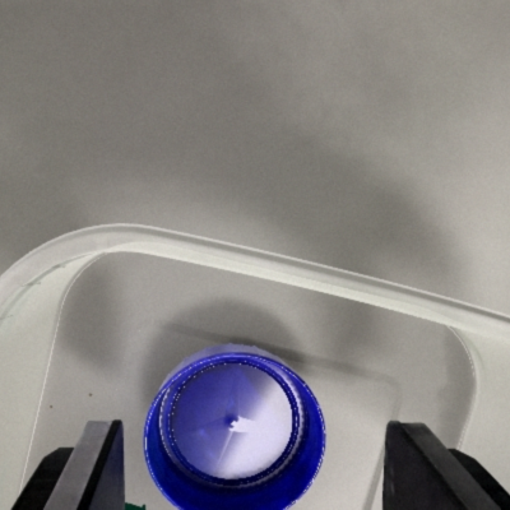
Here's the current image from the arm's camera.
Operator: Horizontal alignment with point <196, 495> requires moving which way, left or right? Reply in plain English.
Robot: To bring the tool in line with point <196, 495>, nudge it left.
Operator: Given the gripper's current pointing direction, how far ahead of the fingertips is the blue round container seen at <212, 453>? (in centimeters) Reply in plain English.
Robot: Moving straight along its axis, the tool tip reaches the level of the blue round container seen at <212, 453> after 2.5 centimeters.
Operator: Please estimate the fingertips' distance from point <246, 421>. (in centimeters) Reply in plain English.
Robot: Point <246, 421> sits 2.5 centimeters from the gripper's fingertips.
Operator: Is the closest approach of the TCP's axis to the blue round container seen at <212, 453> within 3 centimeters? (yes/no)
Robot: yes
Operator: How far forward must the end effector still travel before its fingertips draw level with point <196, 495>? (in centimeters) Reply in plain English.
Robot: Projected onto the approach axis, the distance from the fingertips to point <196, 495> comes to 2.0 centimeters.
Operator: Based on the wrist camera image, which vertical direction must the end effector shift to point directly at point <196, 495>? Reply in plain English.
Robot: For the fingers to point right at point <196, 495>, the wrist-cam view says move down.
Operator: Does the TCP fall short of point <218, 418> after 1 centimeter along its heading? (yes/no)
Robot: yes
